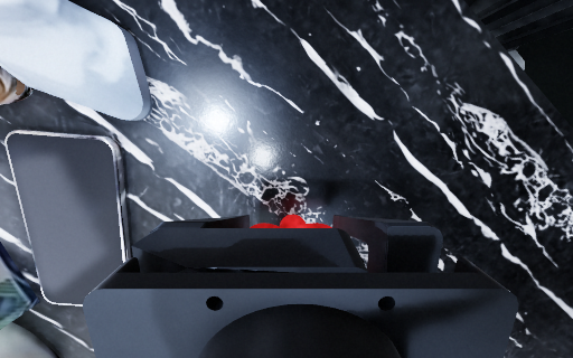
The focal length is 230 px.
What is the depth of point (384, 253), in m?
0.082
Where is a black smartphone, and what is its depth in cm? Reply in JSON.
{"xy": [69, 262], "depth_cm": 18.0}
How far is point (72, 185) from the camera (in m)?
0.165
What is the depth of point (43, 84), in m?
0.142
